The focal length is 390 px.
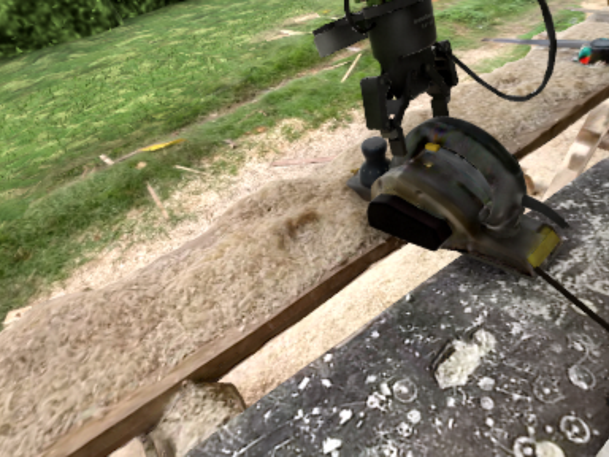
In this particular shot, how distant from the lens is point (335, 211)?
59.3 centimetres

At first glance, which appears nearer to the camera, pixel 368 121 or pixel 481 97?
pixel 368 121

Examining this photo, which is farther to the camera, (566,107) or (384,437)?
(566,107)

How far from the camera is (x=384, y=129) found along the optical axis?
44.1cm

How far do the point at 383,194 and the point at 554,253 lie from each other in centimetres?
22.5

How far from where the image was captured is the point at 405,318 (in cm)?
44.6

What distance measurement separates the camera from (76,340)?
50.1 centimetres

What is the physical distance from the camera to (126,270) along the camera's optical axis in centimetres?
194.4

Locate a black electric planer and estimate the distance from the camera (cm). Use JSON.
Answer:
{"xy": [427, 208], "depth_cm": 48.4}

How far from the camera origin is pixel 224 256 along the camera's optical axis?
22.82 inches

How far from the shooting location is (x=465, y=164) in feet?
1.700

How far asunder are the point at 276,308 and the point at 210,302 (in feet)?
0.300

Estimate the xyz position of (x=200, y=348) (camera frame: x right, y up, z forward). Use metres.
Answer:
(-0.125, -0.145, 0.480)

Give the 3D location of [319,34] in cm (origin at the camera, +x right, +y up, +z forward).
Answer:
(1.9, 23.3, 46.5)

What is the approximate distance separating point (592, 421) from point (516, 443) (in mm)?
71

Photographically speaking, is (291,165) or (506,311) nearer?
(506,311)

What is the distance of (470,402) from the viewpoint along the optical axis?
35.8 centimetres
